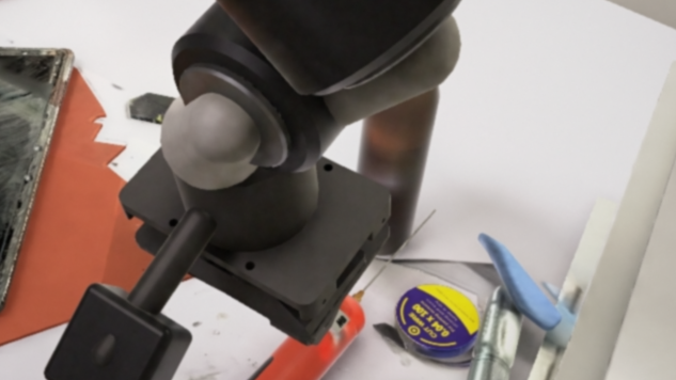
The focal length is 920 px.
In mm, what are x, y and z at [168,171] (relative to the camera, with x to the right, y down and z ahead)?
(-74, -8, 396)

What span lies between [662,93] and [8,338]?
1.286ft

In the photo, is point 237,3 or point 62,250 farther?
point 62,250

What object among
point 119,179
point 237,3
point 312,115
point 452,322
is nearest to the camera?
point 237,3

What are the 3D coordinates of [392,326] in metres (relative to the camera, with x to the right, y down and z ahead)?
(0.032, 0.080, 0.545)

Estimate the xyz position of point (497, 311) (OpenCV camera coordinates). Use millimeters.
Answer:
(90, 69, 531)

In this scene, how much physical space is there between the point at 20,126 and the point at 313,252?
13.80 inches

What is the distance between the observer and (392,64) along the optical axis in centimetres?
23.4

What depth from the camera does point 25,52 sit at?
2.305 ft

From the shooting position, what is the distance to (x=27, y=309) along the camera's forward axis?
530 millimetres

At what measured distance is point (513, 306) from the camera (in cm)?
53.4

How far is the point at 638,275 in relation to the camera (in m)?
0.402

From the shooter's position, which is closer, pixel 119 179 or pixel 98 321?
pixel 98 321

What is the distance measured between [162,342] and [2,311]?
239 mm

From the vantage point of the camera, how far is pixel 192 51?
27.3 cm

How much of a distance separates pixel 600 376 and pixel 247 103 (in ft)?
0.633

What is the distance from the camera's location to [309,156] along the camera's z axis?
281 mm

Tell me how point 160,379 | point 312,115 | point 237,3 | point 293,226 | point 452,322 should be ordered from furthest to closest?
point 452,322 → point 293,226 → point 160,379 → point 312,115 → point 237,3

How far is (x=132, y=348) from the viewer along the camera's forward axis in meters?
0.332

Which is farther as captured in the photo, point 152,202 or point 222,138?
point 152,202

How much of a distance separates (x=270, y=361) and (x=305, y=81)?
0.280m

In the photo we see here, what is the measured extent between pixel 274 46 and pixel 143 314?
0.469 ft

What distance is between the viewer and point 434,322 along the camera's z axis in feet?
1.774
